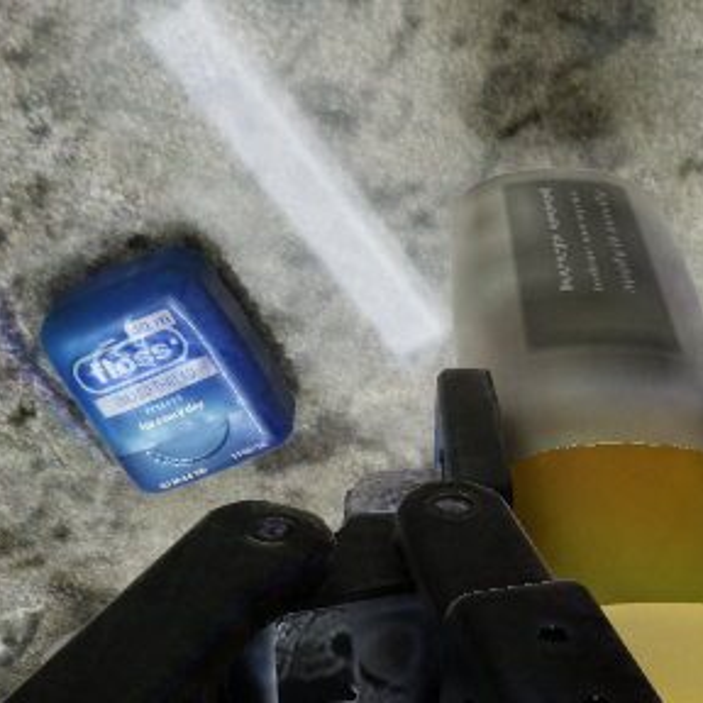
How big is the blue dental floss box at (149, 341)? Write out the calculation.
True size ≈ 5.3 cm
Edges: (104, 270), (228, 468)
Size in the image = sqrt((228 - 104)^2 + (468 - 270)^2) = 234 px
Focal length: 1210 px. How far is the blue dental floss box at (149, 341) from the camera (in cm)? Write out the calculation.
Depth = focal length * true size / size in the image = 1210 * 5.3 / 234 = 27.4 cm
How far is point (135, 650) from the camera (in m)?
0.099
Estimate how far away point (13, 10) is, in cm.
24.0
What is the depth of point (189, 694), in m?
0.098
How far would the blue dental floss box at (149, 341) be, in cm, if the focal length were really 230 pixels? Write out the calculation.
Depth = focal length * true size / size in the image = 230 * 5.3 / 234 = 5.2 cm
